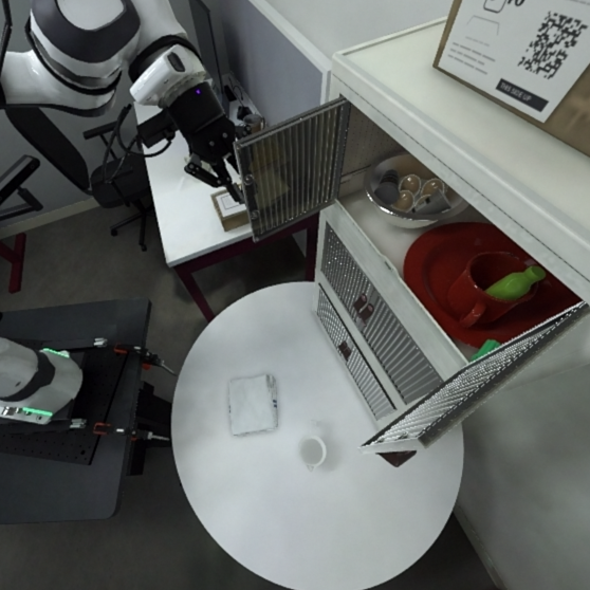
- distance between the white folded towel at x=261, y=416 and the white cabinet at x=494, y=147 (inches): 34.3
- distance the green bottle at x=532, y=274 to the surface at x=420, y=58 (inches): 12.5
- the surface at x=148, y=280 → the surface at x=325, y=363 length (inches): 64.7
